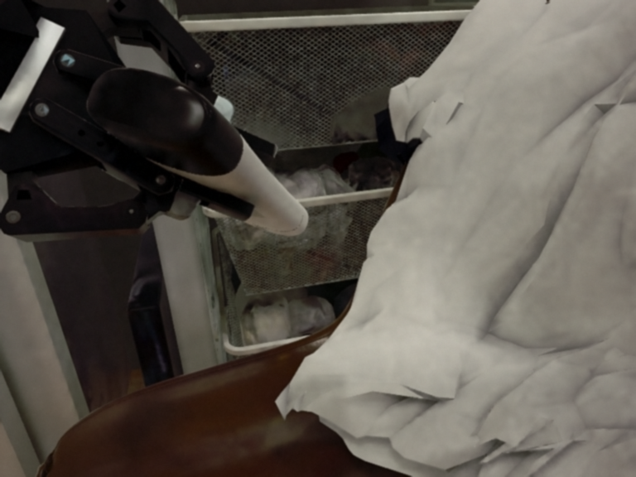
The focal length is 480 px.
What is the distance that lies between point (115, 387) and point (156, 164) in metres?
0.980

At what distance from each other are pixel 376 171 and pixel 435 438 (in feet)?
1.317

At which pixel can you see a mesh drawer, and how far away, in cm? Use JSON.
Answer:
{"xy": [253, 20], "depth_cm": 46.3}

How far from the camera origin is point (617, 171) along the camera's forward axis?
323mm

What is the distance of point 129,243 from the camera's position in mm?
1091

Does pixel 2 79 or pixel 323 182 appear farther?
pixel 323 182

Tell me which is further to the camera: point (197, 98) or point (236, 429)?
point (236, 429)

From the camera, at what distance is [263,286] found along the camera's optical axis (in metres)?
0.649

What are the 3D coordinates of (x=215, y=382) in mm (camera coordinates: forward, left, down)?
(519, 110, 155)

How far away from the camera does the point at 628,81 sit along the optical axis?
0.347 metres

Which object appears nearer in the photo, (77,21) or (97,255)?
(77,21)

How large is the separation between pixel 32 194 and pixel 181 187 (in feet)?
0.204

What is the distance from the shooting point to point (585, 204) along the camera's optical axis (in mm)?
335

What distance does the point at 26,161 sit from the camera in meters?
0.213

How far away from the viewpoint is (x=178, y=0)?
0.911 metres

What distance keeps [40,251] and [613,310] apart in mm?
744

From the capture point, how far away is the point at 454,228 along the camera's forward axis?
423 mm

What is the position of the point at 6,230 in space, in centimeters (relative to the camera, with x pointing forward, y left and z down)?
(20.4, 13.2, -0.3)
